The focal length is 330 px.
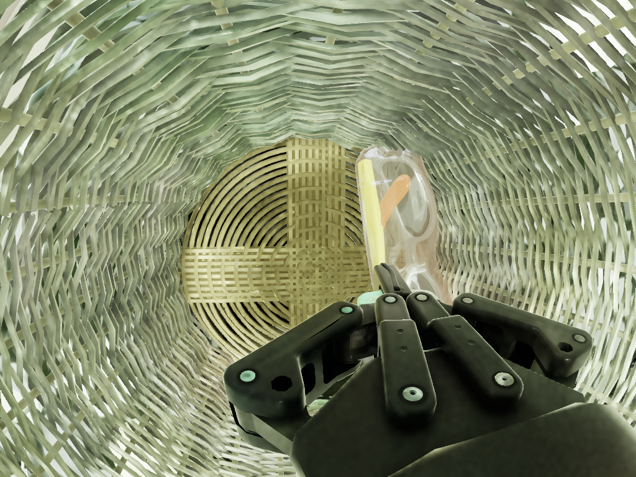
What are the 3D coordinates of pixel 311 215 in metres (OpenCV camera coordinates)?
(-0.004, -0.015, 0.213)

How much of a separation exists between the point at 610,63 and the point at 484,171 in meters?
0.200

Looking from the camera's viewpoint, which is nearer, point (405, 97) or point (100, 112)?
point (100, 112)

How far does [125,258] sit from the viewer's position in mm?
137

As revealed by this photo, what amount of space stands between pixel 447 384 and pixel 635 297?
0.095 metres

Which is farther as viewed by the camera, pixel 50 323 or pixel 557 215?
pixel 557 215

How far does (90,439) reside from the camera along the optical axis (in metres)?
0.089

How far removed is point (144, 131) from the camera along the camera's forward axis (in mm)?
98

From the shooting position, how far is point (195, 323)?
0.712 ft

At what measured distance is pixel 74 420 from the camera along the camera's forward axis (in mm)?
86

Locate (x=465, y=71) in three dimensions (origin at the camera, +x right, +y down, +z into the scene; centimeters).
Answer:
(5.0, -5.7, 9.3)

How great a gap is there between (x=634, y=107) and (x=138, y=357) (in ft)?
1.556

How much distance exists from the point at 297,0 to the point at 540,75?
0.254 ft

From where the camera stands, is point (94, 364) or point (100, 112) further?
point (94, 364)

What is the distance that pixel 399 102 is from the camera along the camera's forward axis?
13.0cm

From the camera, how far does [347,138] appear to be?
0.192 metres

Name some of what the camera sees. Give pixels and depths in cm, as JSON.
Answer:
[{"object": "wicker basket", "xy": [387, 116], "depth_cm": 14.7}]

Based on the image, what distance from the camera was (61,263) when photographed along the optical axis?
89 mm
